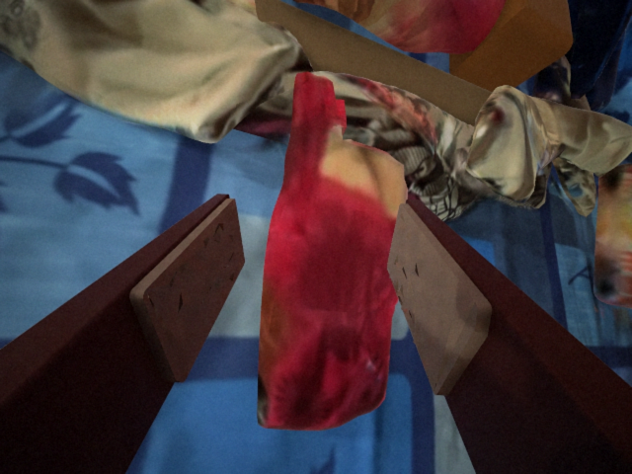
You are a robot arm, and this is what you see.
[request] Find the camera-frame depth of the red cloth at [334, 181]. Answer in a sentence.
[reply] The range from the camera to the red cloth at [334, 181] is 12.8 cm.
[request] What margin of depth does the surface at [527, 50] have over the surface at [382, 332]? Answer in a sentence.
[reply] The offset in depth of the surface at [527, 50] relative to the surface at [382, 332] is 10.9 cm.
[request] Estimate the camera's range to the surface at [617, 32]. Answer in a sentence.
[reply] The distance between the lens and the surface at [617, 32] is 25.4 cm.
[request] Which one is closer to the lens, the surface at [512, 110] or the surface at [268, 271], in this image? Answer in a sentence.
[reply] From the camera's viewpoint, the closer of the surface at [512, 110] and the surface at [268, 271] is the surface at [268, 271].
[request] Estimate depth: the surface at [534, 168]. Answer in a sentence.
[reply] Looking through the camera, the surface at [534, 168] is about 24.2 cm away.
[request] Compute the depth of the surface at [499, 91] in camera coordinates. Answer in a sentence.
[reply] From where the picture was taken, the surface at [499, 91] is about 22.9 cm away.
